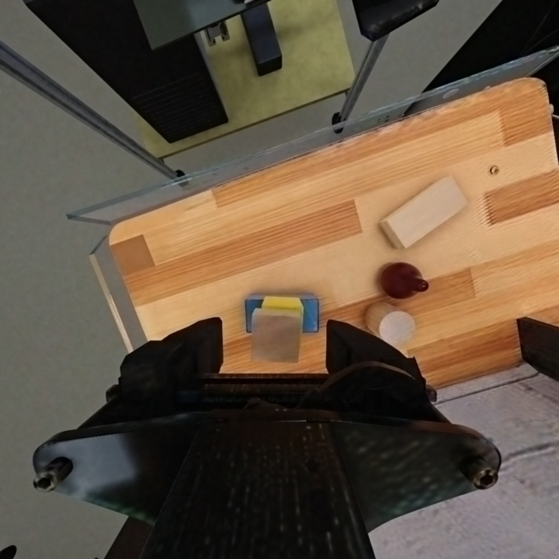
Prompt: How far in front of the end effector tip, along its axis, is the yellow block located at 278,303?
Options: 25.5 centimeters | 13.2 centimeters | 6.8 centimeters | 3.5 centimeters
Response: 3.5 centimeters

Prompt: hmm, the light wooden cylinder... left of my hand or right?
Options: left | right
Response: right

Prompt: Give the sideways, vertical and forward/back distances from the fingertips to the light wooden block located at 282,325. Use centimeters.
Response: 0.4 centimeters to the right, 0.3 centimeters up, 1.4 centimeters forward

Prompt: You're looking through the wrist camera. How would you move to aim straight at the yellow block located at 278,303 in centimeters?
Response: 0.2 centimeters to the right, 1.2 centimeters up

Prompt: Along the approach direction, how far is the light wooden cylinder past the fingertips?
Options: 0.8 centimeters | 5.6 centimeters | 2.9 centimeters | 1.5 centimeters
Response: 5.6 centimeters

